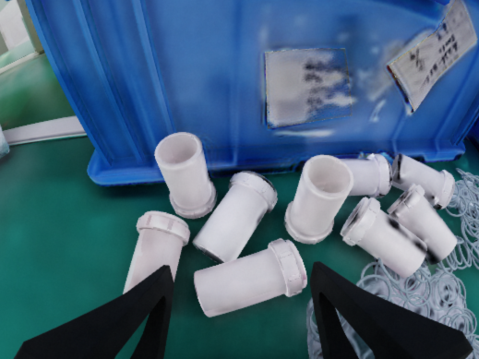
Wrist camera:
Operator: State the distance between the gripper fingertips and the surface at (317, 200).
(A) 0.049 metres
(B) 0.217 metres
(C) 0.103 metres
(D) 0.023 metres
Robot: A
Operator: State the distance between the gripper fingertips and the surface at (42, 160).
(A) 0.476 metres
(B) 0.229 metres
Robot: B
